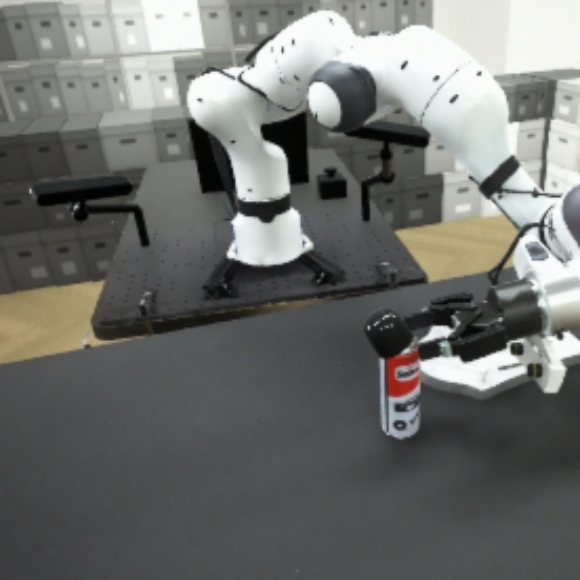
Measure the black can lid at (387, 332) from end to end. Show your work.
True size ~ 6.1 cm
Edge pixels: (374, 312), (400, 352)
Apparent size = sqrt((400 - 374)**2 + (352 - 312)**2) = 48 px
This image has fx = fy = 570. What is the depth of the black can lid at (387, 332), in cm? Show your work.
Depth = focal length * true size / apparent size = 570 * 6.1 / 48 = 72.4 cm
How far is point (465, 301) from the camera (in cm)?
77.8
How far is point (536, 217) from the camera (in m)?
0.836
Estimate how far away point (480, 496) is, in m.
0.689
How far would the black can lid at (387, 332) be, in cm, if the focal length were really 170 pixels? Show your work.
Depth = focal length * true size / apparent size = 170 * 6.1 / 48 = 21.6 cm
